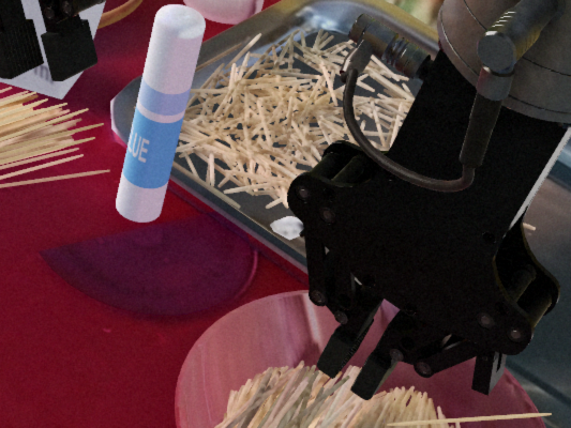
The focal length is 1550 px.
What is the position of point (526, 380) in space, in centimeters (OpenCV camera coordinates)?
(10.4, 7.2, 66.8)

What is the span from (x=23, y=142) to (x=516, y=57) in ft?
1.224

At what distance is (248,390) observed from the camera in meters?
0.615

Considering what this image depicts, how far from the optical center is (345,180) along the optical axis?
49.3 cm

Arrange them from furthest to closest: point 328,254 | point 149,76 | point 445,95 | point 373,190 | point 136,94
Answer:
point 136,94 → point 149,76 → point 328,254 → point 373,190 → point 445,95

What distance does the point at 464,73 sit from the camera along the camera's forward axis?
0.425 meters

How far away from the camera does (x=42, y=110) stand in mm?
726

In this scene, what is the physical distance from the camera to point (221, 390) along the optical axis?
2.003ft

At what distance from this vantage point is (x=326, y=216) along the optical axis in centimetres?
49.5

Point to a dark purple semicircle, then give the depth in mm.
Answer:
(168, 268), 668 mm

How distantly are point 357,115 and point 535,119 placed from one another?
0.345 meters

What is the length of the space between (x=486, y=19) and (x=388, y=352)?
146 millimetres

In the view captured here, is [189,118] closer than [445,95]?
No

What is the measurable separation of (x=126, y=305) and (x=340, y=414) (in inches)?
4.07

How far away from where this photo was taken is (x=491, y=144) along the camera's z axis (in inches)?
17.70

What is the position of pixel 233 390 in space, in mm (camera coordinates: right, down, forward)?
(-21, 70, 617)

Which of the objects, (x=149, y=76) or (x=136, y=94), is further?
(x=136, y=94)

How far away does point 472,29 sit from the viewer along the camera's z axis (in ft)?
1.373
